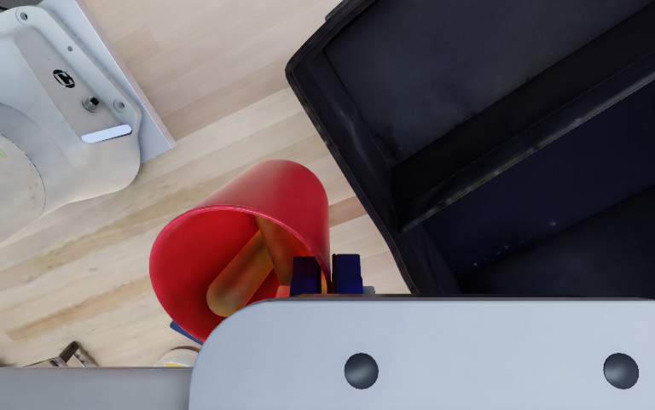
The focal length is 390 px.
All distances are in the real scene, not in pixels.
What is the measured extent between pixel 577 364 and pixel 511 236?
1.664 feet

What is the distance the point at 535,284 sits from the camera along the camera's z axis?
0.476 m

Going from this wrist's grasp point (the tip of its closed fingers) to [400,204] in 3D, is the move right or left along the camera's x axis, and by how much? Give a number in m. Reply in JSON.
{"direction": "right", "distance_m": 0.072}

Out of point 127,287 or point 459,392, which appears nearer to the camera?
point 459,392

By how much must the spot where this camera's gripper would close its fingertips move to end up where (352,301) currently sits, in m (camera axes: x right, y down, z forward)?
(0.005, -0.012, -0.100)

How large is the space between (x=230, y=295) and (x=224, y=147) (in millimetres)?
373

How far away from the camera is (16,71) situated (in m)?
0.395

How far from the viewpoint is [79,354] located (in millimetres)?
704

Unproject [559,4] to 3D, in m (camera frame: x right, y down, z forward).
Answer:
(0.237, -0.205, 0.397)

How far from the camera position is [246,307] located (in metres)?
0.069

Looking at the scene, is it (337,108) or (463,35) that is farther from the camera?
(463,35)

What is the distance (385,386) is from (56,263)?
28.62 inches

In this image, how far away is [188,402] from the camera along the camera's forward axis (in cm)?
9.2

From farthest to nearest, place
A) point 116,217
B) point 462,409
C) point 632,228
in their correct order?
point 116,217
point 632,228
point 462,409

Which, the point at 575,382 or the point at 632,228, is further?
the point at 632,228

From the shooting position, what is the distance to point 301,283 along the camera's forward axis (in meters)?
0.147

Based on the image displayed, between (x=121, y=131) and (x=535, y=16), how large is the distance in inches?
18.92

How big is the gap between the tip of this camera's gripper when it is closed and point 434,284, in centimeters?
25.6

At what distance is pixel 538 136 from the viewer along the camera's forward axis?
30.2cm

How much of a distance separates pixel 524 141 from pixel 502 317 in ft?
0.924

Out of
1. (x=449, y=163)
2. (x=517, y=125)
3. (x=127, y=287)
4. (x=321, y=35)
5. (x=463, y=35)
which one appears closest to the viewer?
(x=321, y=35)

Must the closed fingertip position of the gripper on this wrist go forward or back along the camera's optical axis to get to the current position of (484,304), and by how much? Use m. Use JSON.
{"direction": "back", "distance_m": 0.101}

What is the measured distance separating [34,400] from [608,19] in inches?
20.81

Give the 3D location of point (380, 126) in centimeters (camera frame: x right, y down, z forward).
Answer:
(6.5, -9.5, 47.0)

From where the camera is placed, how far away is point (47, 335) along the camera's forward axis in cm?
71.2

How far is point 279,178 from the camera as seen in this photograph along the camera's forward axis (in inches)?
7.14

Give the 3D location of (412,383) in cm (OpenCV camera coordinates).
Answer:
(1.5, 3.1, 6.7)
